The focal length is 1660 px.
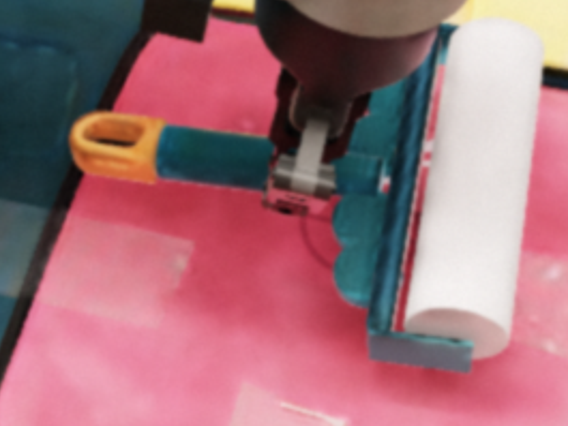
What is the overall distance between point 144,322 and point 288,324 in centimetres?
6.9

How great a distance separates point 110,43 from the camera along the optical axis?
0.896 meters

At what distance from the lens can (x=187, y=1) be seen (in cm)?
61.6

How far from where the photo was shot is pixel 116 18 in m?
0.906

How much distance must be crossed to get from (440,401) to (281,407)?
72 millimetres

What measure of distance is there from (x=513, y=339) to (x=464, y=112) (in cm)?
11.0

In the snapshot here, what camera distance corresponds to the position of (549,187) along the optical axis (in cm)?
83.1

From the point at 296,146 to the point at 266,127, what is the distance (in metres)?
0.138

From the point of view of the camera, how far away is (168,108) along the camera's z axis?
86.7cm

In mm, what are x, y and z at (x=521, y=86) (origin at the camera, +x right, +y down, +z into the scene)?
(108, -58, 769)

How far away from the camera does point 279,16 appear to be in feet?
2.110

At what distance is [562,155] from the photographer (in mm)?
841

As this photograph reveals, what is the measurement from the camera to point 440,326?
71.8 cm

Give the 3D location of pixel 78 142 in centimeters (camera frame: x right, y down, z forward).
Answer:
(-9.8, -3.4, 78.5)
